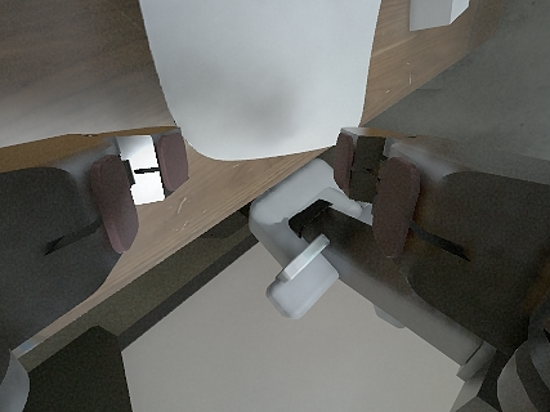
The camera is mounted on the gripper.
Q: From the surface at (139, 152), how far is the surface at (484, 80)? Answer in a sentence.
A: distance from the surface at (139, 152) to the surface at (484, 80) is roughly 44.9 in
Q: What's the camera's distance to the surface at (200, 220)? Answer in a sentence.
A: The distance between the camera and the surface at (200, 220) comes out to 11.4 in.
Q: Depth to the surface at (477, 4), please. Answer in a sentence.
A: The surface at (477, 4) is at a depth of 22.1 in.
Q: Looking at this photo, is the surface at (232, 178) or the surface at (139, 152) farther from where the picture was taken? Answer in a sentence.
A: Between the surface at (232, 178) and the surface at (139, 152), the greater distance from the camera belongs to the surface at (232, 178).
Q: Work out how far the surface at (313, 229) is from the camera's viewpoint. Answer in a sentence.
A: The distance from the camera to the surface at (313, 229) is 23.1 in.
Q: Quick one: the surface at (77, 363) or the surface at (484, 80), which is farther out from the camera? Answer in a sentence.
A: For the surface at (484, 80) versus the surface at (77, 363), the deeper object is the surface at (77, 363).
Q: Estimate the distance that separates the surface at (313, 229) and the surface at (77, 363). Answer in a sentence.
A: From the surface at (313, 229) to the surface at (77, 363) it is 48.2 in.
